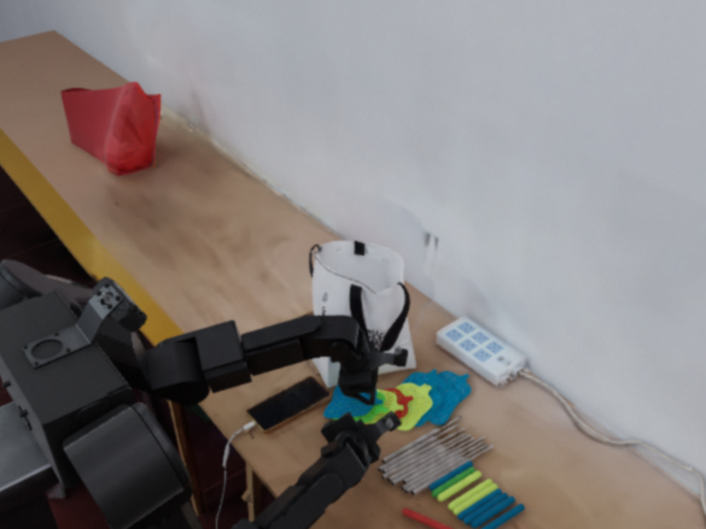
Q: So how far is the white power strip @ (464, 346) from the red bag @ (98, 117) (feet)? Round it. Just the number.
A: 5
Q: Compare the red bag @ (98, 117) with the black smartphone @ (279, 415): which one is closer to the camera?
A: black smartphone
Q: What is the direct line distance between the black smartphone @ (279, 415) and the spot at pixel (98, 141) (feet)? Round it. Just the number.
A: 4
